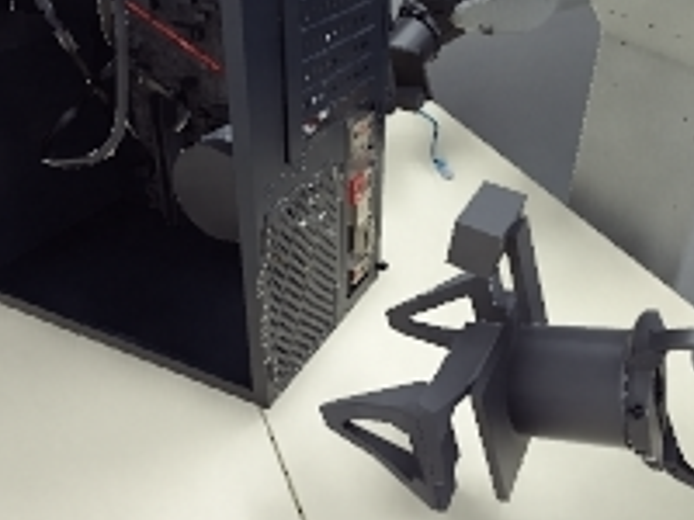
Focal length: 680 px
Query: How far does the black computer tower located at 78,171 lie from the point of view of this shot? Answer in cm. Leave out the unit.
Result: 67.4
Query: From where the camera sits, does the point at 553,421 lie nearer than the point at 140,480?
Result: Yes
Query: Estimate depth: the point at 477,46. Answer in cm. Leave out the unit.
Result: 158.2
Query: Need the farther of the point at 144,91 and the point at 608,175 from the camera.
Result: point at 608,175
Query: The point at 685,320 further away than the point at 567,88?
Result: No
Query: The point at 144,91 from the black computer tower located at 78,171, distance? Answer in cm. Leave out the unit.
Result: 10.5
